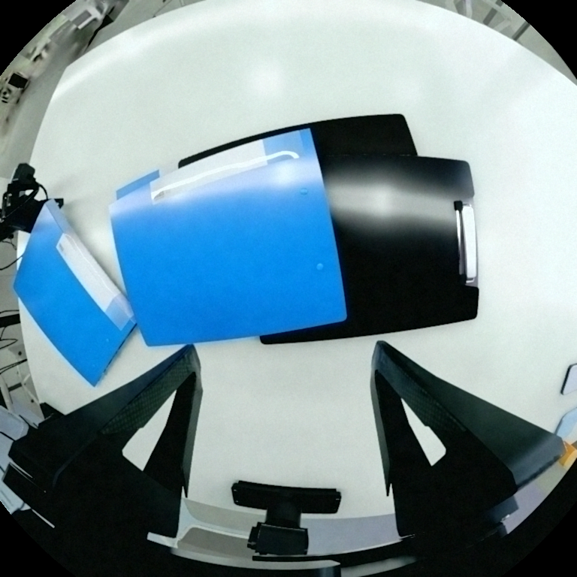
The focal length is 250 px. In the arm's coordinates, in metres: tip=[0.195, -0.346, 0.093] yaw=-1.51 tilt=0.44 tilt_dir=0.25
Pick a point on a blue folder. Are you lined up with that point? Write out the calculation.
Blue folder: at (68, 270)
Where the gripper would land: (301, 298)
Gap right in the image ≈ -0.391 m
Gap up in the image ≈ 0.052 m
Image right, in the arm's axes = (cos(yaw), sin(yaw)) = (cos(-1.51), sin(-1.51)) = (0.061, -0.998)
Image up, in the arm's axes = (-sin(yaw), cos(yaw)) = (0.998, 0.061)
Move = gap right × image right + gap up × image up = -0.391 × (0.061, -0.998) + 0.052 × (0.998, 0.061) = (0.028, 0.393) m
New position = tip + move = (0.195, -0.346) + (0.028, 0.393) = (0.223, 0.047) m
Distance to move = √(0.028² + 0.393²) = 0.394 m
Lined up (within 0.02 m)? 0.394 ≥ 0.02, so no
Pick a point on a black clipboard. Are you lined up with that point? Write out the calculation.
Black clipboard: at (394, 237)
Where the gripper would land: (301, 298)
Gap right in the image ≈ 0.113 m
Gap up in the image ≈ 0.070 m
Image right, in the arm's axes = (cos(yaw), sin(yaw)) = (cos(-1.51), sin(-1.51)) = (0.061, -0.998)
Image up, in the arm's axes = (-sin(yaw), cos(yaw)) = (0.998, 0.061)
Move = gap right × image right + gap up × image up = 0.113 × (0.061, -0.998) + 0.070 × (0.998, 0.061) = (0.077, -0.109) m
New position = tip + move = (0.195, -0.346) + (0.077, -0.109) = (0.272, -0.455) m
Distance to move = √(0.077² + (-0.109)²) = 0.133 m
Lined up (within 0.02 m)? 0.133 ≥ 0.02, so no
